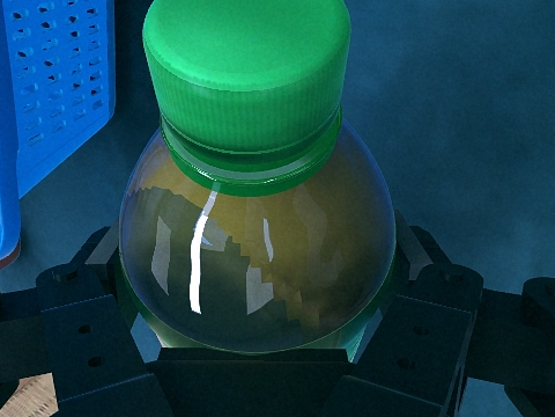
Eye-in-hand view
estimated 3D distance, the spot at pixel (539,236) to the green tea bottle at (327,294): 5.5in
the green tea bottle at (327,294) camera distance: 3.9in
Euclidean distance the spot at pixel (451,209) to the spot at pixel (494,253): 1.0in
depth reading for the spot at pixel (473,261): 8.7in
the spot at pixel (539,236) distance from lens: 8.1in
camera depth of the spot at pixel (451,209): 8.6in
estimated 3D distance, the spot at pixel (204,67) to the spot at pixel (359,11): 6.0in
